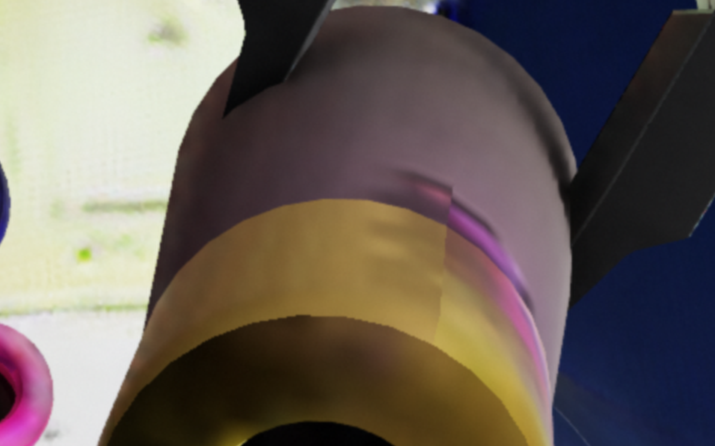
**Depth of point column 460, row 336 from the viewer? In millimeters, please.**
77 mm

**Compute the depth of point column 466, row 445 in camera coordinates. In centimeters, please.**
7.4 cm

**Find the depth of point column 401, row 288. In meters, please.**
0.079 m

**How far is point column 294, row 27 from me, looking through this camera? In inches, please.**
5.5 in

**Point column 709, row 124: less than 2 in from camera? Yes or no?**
No

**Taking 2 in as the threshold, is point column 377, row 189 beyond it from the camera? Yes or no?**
Yes

